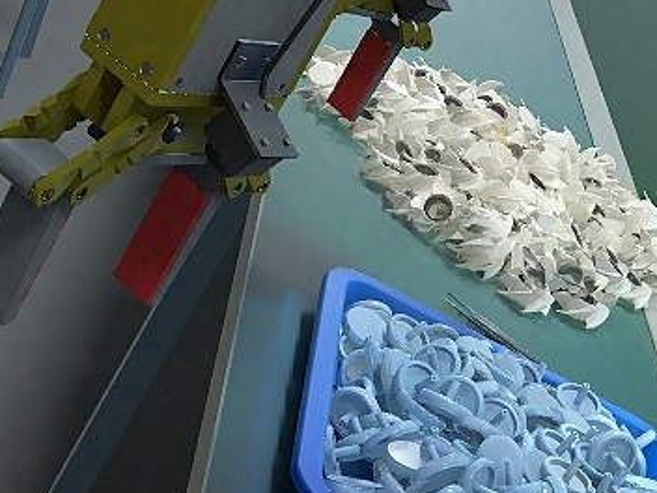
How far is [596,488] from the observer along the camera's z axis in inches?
43.44

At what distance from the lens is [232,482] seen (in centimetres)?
99.2

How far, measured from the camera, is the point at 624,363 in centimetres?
147.0

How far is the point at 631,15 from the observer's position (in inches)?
114.07

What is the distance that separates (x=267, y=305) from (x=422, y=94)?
0.508 meters

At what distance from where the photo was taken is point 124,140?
0.726m

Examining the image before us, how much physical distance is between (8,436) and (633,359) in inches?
45.75

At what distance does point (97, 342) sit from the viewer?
279.9 cm

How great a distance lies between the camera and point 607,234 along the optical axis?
1.623m

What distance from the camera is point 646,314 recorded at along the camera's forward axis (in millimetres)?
1603

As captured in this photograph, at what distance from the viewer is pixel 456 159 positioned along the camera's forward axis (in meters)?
1.533

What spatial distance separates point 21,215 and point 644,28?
7.282 feet

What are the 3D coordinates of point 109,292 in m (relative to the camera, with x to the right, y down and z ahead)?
(-0.330, 0.069, 2.964)

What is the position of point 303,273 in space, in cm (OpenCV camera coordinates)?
(-1.6, 1.8, 129.2)

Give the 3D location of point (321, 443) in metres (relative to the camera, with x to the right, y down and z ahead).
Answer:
(-0.003, 0.102, 1.006)

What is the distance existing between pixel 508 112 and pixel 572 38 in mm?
745

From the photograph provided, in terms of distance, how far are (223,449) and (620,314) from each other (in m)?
0.628
